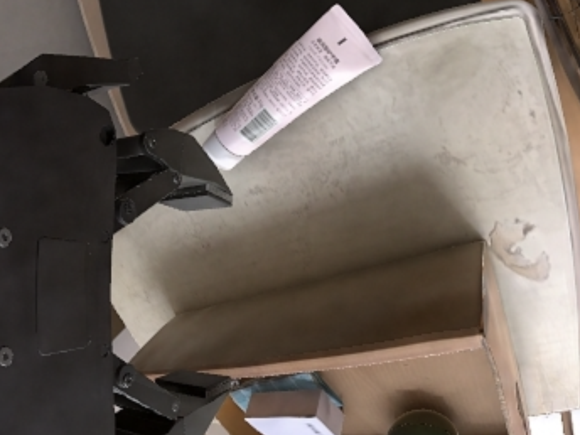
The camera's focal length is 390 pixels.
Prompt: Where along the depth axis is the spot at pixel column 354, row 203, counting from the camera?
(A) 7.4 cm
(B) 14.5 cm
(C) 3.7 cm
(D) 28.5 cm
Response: D

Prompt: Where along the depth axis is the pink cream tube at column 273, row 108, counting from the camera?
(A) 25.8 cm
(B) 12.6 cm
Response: A

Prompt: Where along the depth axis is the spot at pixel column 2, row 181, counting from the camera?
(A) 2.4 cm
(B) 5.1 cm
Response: B

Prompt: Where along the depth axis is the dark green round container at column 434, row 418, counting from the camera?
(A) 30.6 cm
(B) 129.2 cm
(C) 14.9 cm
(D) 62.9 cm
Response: A

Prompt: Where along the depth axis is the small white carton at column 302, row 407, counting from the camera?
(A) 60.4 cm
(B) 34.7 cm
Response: B

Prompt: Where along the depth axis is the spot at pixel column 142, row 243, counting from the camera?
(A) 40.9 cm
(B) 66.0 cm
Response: A

